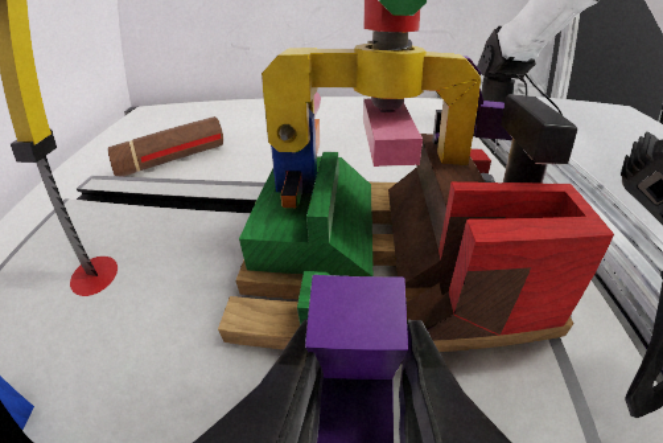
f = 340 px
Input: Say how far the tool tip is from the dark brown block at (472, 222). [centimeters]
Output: 5.1 cm.
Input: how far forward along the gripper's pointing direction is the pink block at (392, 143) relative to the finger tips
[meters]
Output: 0.066 m.
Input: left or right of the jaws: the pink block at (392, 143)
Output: Right.
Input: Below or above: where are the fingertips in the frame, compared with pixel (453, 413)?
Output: Above.
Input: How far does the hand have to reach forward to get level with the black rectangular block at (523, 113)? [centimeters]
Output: 6.8 cm.
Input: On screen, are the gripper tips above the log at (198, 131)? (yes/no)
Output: No.
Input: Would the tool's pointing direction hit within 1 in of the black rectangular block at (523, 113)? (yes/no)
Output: No.
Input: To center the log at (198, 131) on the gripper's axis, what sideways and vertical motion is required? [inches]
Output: 9.1 in to the left, then 2.2 in down.
